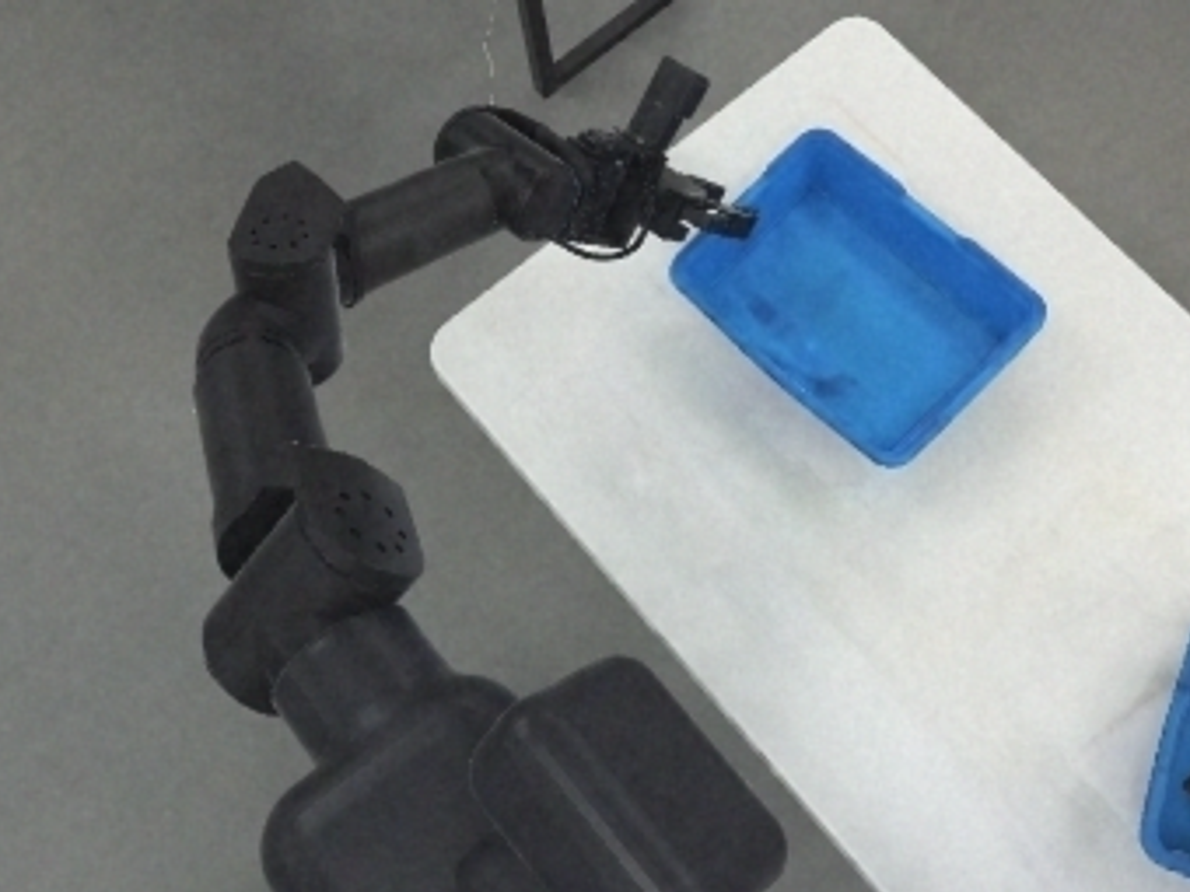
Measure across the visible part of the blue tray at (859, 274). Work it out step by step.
Actual size ≈ 32.2 cm
Edge pixels: (742, 194), (975, 398)
Apparent size = sqrt((975 - 742)^2 + (398 - 194)^2) = 310 px
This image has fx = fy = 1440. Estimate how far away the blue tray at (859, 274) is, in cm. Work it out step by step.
Distance from the camera = focal length * actual size / apparent size = 1440 * 32.2 / 310 = 149.6 cm
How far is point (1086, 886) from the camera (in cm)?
134.7
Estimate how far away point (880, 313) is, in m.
1.523
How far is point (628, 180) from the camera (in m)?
1.356
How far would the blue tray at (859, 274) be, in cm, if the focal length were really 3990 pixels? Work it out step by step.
Distance from the camera = focal length * actual size / apparent size = 3990 * 32.2 / 310 = 414.4 cm
